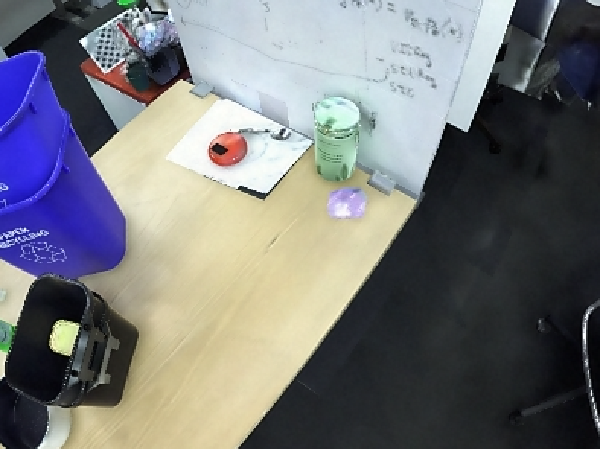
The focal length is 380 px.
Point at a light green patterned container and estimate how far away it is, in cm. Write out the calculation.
Pixel: (334, 128)
Edge pixels: (315, 140), (359, 138)
Size in the image = √((359 − 315)² + (140 − 138)²) = 44 px
Actual size ≈ 8.4 cm
Distance = focal length × actual size ÷ size in the image = 380 × 8.4 ÷ 44 = 72.5 cm
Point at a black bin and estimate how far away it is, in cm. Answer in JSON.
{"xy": [66, 378], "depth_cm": 42.3}
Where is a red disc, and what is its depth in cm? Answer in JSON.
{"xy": [233, 149], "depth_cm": 84.3}
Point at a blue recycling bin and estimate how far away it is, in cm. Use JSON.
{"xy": [8, 130], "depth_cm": 37.8}
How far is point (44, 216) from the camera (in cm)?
51.0
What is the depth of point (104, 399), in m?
0.526
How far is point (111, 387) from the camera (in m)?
0.550
